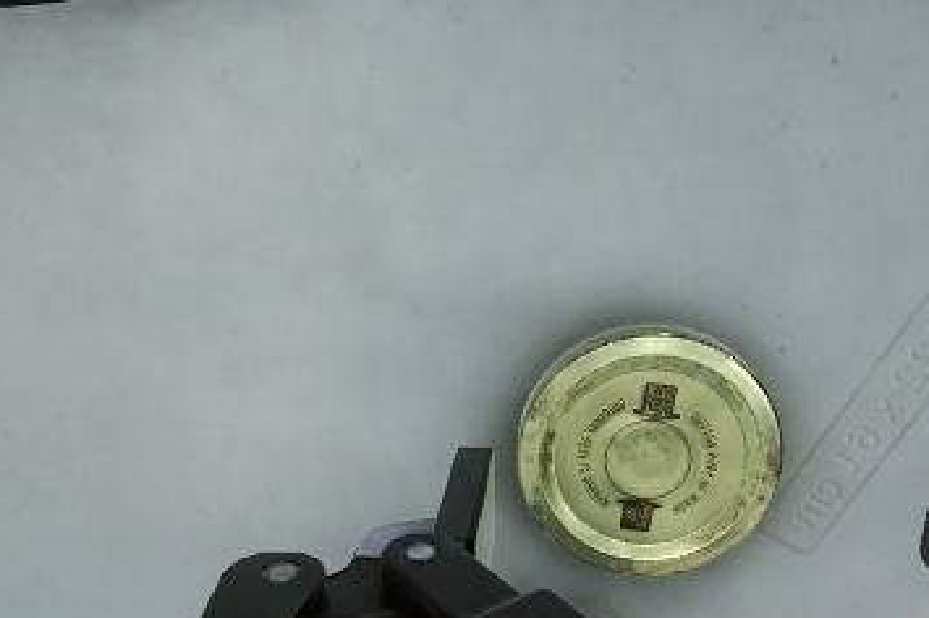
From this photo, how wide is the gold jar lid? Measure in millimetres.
64 millimetres
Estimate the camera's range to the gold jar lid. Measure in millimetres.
197 millimetres
